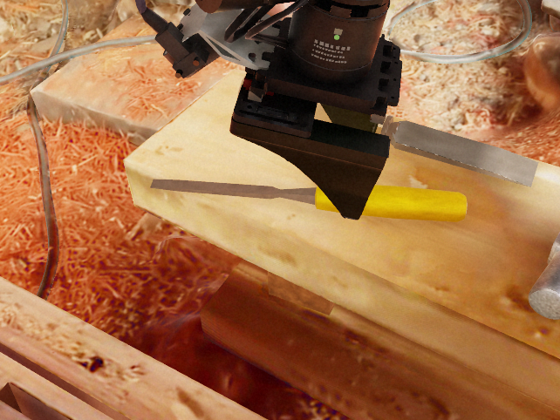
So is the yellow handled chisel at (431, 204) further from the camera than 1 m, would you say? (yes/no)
No.
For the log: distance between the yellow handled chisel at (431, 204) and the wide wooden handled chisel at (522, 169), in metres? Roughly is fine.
About 0.09 m apart.
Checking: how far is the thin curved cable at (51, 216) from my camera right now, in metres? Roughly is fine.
That's 0.97 m.
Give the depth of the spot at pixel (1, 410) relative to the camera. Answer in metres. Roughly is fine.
Roughly 0.53 m from the viewpoint.
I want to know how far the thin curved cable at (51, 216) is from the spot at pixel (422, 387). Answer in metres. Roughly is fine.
~0.51 m
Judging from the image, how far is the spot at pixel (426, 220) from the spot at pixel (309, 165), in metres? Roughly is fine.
approx 0.13 m
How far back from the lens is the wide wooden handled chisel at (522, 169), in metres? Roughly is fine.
0.64 m or so.
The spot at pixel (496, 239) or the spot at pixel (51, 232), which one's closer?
I'd say the spot at pixel (496, 239).
